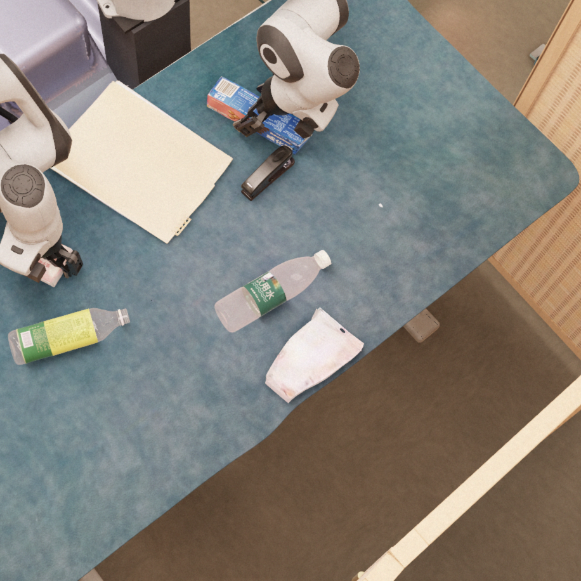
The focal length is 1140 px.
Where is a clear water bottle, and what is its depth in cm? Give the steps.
Location: (285, 276)
Edges: (220, 320), (320, 260)
Size in pixels = √((320 - 220)² + (320 - 260)²) = 117 px
Real size ≈ 20.9 cm
Distance from the camera = focal length × real size / size in pixels = 1140 × 20.9 / 117 = 203.6 cm
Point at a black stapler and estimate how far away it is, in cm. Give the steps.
Location: (250, 188)
Edges: (242, 193), (292, 151)
Size in pixels = √((292 - 242)² + (193 - 151)²) = 65 px
Real size ≈ 12.4 cm
Distance from the camera = focal length × real size / size in pixels = 1140 × 12.4 / 65 = 217.5 cm
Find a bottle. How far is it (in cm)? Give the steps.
Location: (25, 348)
Edges: (10, 349), (128, 315)
Size in pixels = √((128 - 10)² + (349 - 315)²) = 123 px
Real size ≈ 21.2 cm
Distance from the camera = focal length × real size / size in pixels = 1140 × 21.2 / 123 = 196.5 cm
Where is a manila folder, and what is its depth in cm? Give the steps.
Location: (135, 168)
Edges: (77, 119), (200, 203)
Size in pixels = √((200 - 77)² + (203 - 119)²) = 149 px
Real size ≈ 29.7 cm
Distance from the camera = focal length × real size / size in pixels = 1140 × 29.7 / 149 = 227.2 cm
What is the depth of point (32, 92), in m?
1.786
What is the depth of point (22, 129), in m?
1.869
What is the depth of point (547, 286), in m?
2.655
